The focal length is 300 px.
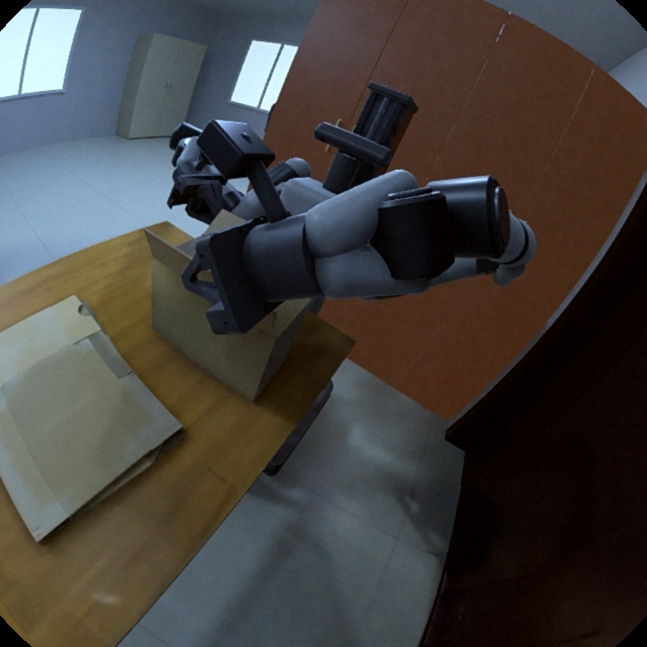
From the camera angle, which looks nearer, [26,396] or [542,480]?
[26,396]

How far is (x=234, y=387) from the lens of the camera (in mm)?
388

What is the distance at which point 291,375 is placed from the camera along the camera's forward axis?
455 millimetres

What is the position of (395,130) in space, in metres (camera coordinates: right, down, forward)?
(0.171, -0.455, 0.596)

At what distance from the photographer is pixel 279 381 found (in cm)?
43.7

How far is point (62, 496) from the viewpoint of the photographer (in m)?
0.184

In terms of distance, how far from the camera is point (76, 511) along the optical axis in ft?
0.602

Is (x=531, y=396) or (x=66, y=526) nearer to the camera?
(x=66, y=526)

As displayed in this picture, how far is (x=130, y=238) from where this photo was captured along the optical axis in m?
0.554

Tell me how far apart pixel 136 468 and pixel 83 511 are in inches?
3.27

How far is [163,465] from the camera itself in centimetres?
27.8

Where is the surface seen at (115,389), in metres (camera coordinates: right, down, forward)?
(-0.256, 0.082, 0.303)

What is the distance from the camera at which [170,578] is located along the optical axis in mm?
189

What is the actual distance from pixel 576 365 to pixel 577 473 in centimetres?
48.9

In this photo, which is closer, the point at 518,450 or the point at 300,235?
the point at 300,235

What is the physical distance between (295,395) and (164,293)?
9.22 inches

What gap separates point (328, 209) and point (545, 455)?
4.029ft
